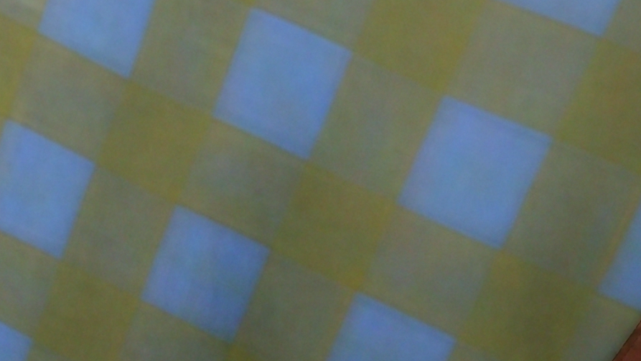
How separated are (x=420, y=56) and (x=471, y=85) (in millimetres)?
14

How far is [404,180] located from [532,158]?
1.25 inches

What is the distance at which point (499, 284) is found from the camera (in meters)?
0.22

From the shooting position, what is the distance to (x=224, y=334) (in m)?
0.24

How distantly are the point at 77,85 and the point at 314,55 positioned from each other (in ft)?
0.22

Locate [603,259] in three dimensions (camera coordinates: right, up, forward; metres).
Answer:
(0.069, -0.019, 0.212)

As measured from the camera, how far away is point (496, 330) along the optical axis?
22.0cm

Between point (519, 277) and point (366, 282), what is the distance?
39mm

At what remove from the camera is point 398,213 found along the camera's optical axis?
8.72 inches

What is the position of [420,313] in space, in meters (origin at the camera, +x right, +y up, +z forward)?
(0.026, -0.034, 0.224)

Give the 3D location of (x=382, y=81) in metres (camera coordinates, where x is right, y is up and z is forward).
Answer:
(0.015, 0.025, 0.218)

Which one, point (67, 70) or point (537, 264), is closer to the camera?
point (537, 264)

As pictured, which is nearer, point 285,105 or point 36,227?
point 285,105

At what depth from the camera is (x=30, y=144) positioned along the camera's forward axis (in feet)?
0.79

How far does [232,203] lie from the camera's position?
0.758 feet

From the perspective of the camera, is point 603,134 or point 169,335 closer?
point 603,134

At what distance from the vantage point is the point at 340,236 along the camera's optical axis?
0.741 feet

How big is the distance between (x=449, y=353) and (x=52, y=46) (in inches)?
5.25

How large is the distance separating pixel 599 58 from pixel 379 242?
2.75 inches

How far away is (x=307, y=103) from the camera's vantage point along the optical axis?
0.731 feet

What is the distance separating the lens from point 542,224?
21.4 cm
